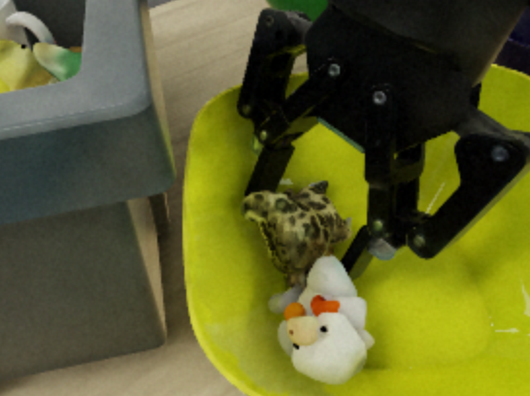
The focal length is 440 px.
Prompt: How far off is the white plush bird located at (323, 327) from the leopard plush toy located at (309, 214)?
Response: 6.6 centimetres.

Prompt: The leopard plush toy located at (309, 214) — depth?
Response: 23.4 centimetres.

Prompt: I'm curious how wide the white plush bird located at (323, 327) is.
Response: 4.5 centimetres.

